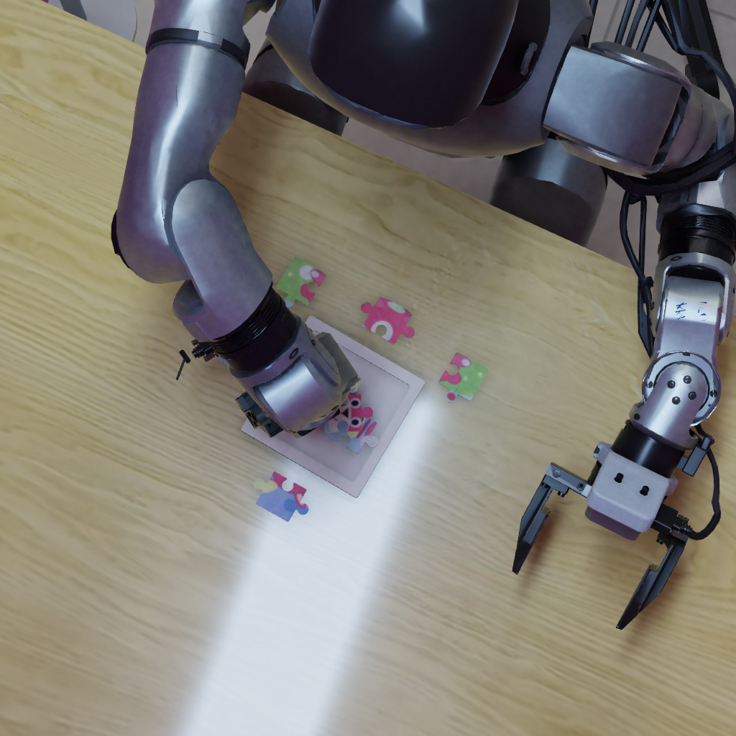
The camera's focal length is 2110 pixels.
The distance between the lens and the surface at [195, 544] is 1.68m.
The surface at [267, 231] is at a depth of 1.73m.
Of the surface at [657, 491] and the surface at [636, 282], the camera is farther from the surface at [636, 282].
